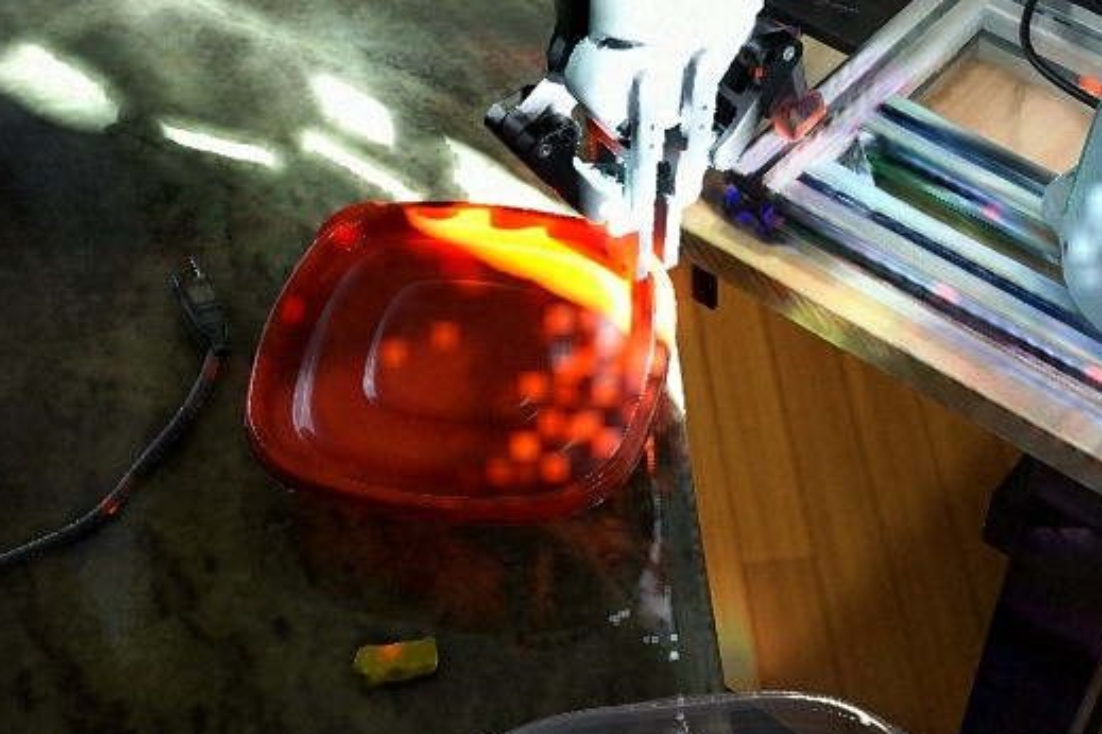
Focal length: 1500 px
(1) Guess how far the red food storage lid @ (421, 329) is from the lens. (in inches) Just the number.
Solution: 23.4
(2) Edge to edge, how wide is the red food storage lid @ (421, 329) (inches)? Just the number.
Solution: 6.3
